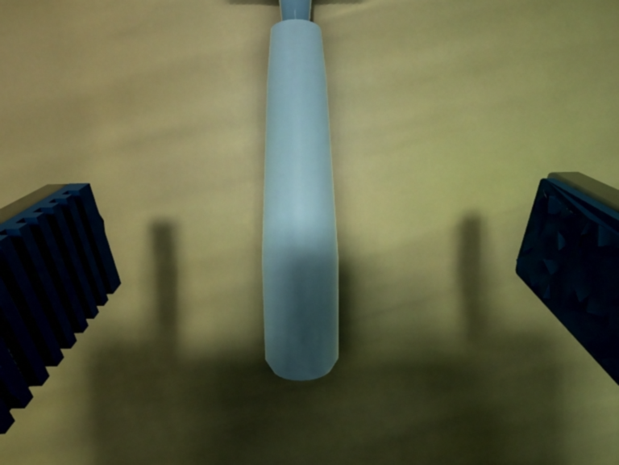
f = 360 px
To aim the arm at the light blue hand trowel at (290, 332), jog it 0.6 cm left and 3.3 cm down.
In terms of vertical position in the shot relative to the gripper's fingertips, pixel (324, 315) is further down.
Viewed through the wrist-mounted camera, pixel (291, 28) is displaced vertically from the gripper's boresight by 3.9 cm up.
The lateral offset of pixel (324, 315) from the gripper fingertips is 0.3 cm right.
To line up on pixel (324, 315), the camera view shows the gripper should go down.
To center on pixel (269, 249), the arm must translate left.
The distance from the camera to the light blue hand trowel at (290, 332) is 9.8 cm.
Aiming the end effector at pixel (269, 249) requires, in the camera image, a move down.
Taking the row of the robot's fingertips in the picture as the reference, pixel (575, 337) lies below it.
